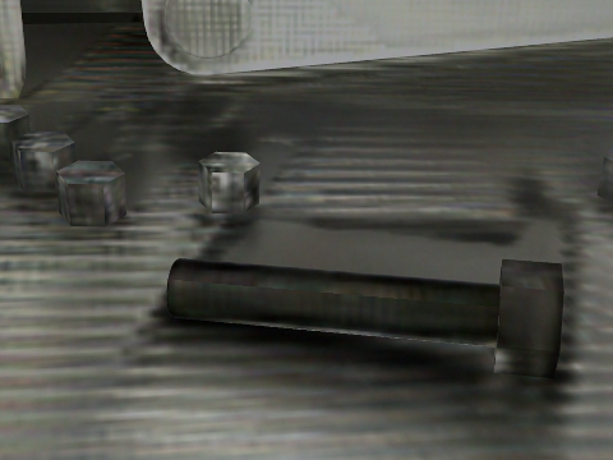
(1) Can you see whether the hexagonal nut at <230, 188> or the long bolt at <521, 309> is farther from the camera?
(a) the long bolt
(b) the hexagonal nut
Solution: (b)
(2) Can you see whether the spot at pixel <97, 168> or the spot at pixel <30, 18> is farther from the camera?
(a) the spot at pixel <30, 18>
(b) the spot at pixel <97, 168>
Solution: (a)
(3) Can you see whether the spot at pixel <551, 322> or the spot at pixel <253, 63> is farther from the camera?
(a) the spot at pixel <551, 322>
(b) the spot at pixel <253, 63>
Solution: (b)
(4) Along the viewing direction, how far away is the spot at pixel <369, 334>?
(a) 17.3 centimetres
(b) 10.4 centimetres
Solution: (a)
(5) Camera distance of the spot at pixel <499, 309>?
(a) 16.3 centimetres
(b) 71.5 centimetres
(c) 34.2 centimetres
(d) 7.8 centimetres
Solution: (a)
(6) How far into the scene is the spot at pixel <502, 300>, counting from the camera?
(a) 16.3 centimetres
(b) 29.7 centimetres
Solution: (a)
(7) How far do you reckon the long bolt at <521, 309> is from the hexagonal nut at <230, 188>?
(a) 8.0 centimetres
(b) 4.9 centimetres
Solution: (a)
